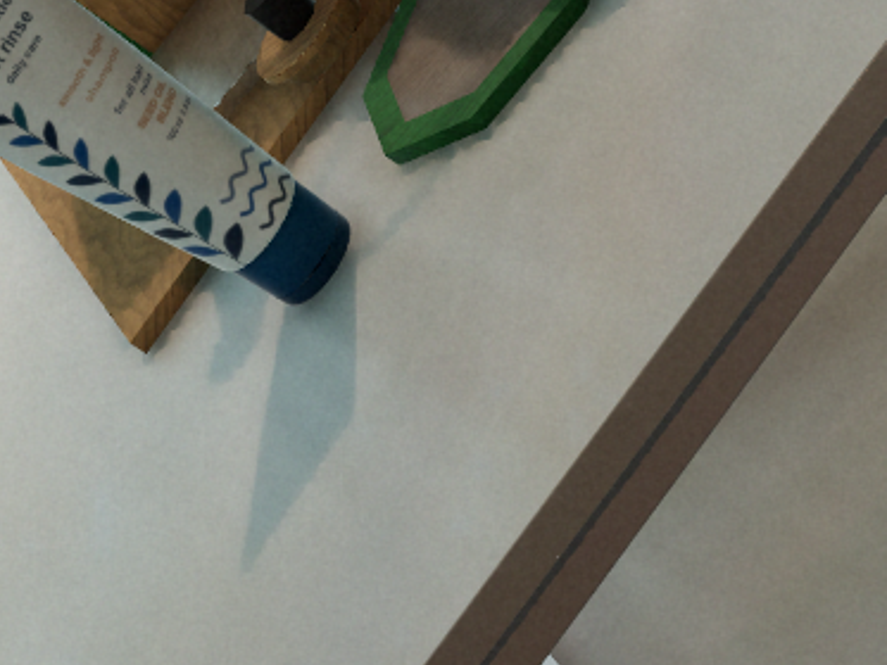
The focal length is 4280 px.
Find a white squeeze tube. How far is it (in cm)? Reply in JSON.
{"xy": [29, 62], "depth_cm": 137.7}
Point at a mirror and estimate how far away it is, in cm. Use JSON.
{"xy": [448, 77], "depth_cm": 140.2}
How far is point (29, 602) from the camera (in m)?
1.472
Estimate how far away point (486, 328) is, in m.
1.291
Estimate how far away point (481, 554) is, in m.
1.212
